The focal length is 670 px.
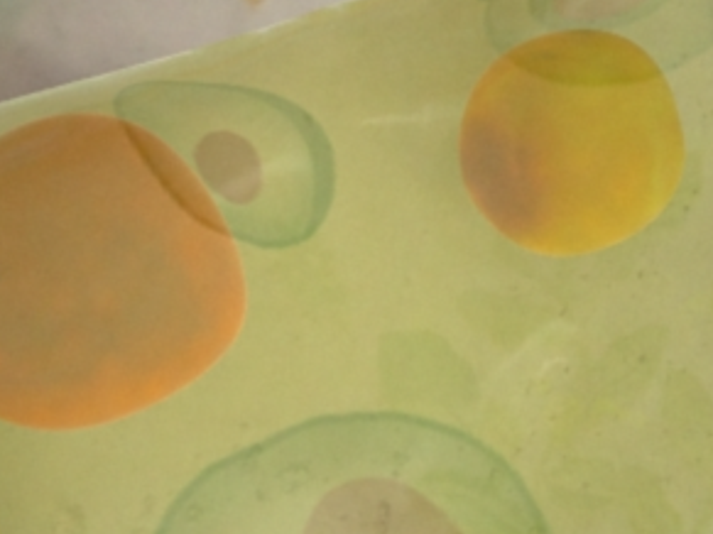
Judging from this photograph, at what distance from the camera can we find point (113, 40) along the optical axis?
0.190m

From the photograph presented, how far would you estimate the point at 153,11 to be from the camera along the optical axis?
0.633ft

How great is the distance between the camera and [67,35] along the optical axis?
0.612ft

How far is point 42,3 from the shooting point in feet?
0.604
